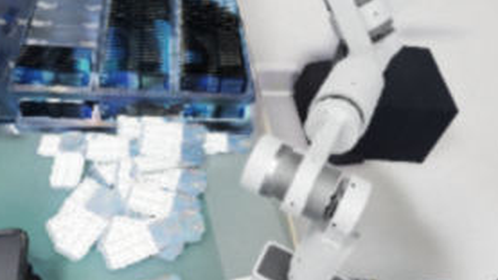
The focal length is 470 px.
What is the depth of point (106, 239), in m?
0.722
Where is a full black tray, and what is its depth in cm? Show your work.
Position in the image: (173, 47)
Edge pixels: (21, 36), (246, 44)
Size in the image = √((246 - 21)² + (44 - 36)²) = 225 px
Physical size ≈ 43.6 cm
Depth = focal length × physical size / size in the image = 470 × 43.6 / 225 = 91.1 cm
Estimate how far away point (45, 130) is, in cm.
85.3
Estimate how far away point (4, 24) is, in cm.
102.6
